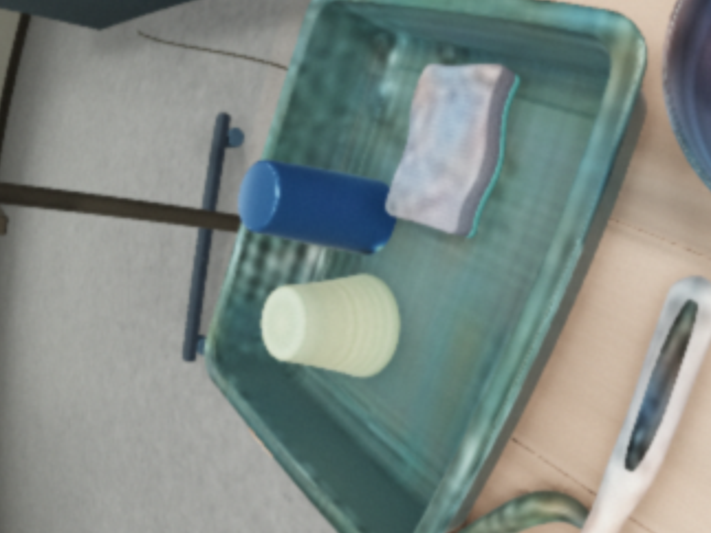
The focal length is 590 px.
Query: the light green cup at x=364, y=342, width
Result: I'd estimate 0.063 metres.
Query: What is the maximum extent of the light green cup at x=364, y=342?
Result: Probably 0.099 metres.
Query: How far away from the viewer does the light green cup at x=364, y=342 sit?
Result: Depth: 0.412 metres.
